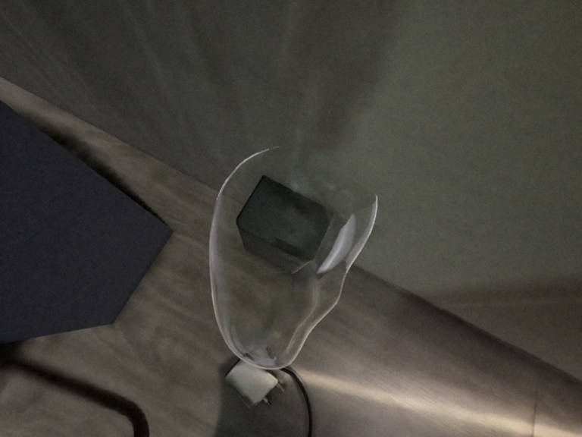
### Check which of the white plug @ (259, 382) and the point at (430, 61) is farther from the camera. Use a full sentence.
When the white plug @ (259, 382) and the point at (430, 61) are compared by camera distance, the farther is the white plug @ (259, 382).

### Measure the straight-line distance from the white plug @ (259, 382) to the point at (260, 1). Use a full sentence.
The straight-line distance between the white plug @ (259, 382) and the point at (260, 1) is 35 cm.

### Determine the distance from the point at (470, 61) to the point at (246, 71). Use a full sentence.
The 3D distance between the point at (470, 61) and the point at (246, 71) comes to 12 cm.

### What distance is the point at (170, 4) from the camera at? Use a full sentence.
Seen from the camera, the point at (170, 4) lies at a depth of 13 cm.

### distance camera the point at (246, 71)
Use a full sentence.
The range from the camera to the point at (246, 71) is 14 cm.

### From the camera, how far is the point at (470, 61)? Use a full sentence.
The picture puts the point at (470, 61) at a depth of 9 cm.

### please estimate depth for the point at (260, 1)
Use a full sentence.
Looking through the camera, the point at (260, 1) is about 11 cm away.

### If I'm looking through this camera, how far away is the point at (579, 99)? Use a full sentence.
The estimated depth of the point at (579, 99) from the camera is 8 cm.

